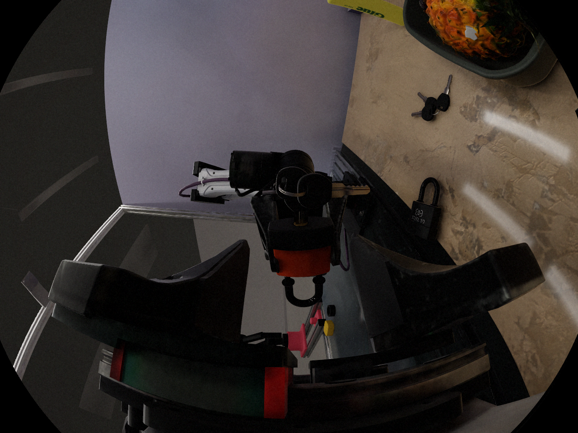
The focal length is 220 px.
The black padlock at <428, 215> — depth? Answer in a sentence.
The black padlock at <428, 215> sits about 25.9 cm away.
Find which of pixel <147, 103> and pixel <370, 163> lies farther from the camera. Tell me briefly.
pixel <147, 103>
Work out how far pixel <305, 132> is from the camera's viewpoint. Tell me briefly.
Depth: 73.6 cm.
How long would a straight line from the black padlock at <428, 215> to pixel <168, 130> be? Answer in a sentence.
I'd say 84.1 cm.
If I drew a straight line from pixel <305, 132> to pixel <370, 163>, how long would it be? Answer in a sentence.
That's roughly 32.5 cm.
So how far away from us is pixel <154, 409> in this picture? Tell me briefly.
Somewhere near 1.8 cm.
